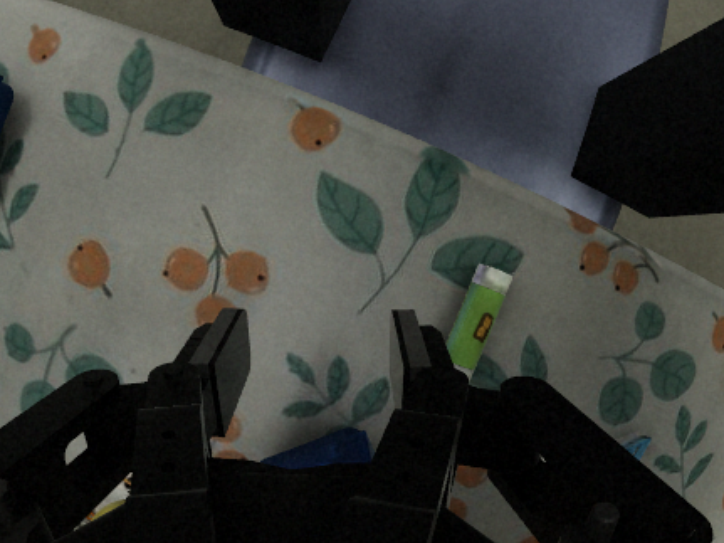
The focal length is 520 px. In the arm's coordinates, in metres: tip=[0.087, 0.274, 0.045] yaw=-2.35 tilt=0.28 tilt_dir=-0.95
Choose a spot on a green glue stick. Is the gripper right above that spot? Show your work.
Green glue stick: at (486, 284)
Going straight down, the gripper lands at: (321, 304)
Offset right in the picture ≈ 0.076 m
Offset up in the picture ≈ 0.010 m
Picture right, in the arm's axes = (cos(yaw), sin(yaw)) = (cos(-2.35), sin(-2.35)) = (-0.703, -0.711)
Picture up, in the arm's axes = (-sin(yaw), cos(yaw)) = (0.711, -0.703)
Move = offset right · picture right + offset up · picture up = 0.076 · (-0.703, -0.711) + 0.010 · (0.711, -0.703) = (-0.046, -0.061) m
Target = tip + move = (0.087, 0.274) + (-0.046, -0.061) = (0.041, 0.213) m
Distance to move = √((-0.046)² + (-0.061)²) = 0.076 m
Lined up (within 0.02 m)? 0.076 ≥ 0.02, so no
